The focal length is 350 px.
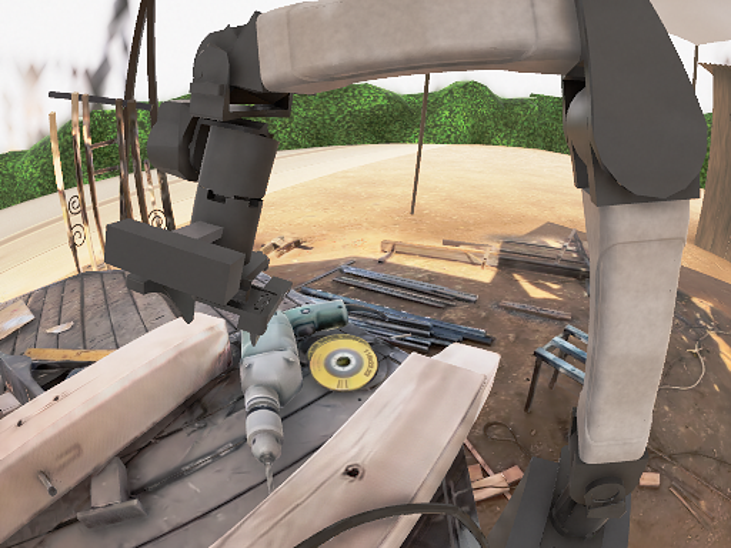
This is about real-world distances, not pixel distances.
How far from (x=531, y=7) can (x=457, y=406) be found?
0.266 metres

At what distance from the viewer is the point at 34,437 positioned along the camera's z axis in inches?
8.08

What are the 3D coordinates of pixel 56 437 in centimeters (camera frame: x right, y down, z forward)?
(-32.1, 17.0, 23.0)

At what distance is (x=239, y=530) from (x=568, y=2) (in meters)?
0.327

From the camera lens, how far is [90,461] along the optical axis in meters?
0.265

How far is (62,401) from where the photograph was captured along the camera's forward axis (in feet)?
0.860

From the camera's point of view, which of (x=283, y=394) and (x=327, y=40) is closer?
(x=327, y=40)

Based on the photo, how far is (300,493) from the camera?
7.21 inches

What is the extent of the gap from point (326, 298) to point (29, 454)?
77.34 inches

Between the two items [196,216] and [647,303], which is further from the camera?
[196,216]

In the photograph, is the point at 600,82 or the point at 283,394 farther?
the point at 283,394

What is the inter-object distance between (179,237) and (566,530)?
16.81 inches

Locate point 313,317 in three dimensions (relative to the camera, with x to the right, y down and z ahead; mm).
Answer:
(-86, 72, 565)

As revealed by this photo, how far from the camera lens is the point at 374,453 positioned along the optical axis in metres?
0.214

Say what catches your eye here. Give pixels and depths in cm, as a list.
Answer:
- electric drill [279, 370]: 42.2 cm
- light wooden beam [109, 393]: 30.2 cm
- brown cardboard sheet [13, 311]: 65.5 cm
- small metal bracket [107, 508]: 23.5 cm
- dark power cord [390, 511]: 16.0 cm
- yellow sanding disc [356, 368]: 50.3 cm

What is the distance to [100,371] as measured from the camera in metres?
0.328

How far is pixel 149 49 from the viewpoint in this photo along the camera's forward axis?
118.8 cm

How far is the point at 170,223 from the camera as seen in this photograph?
5.140ft
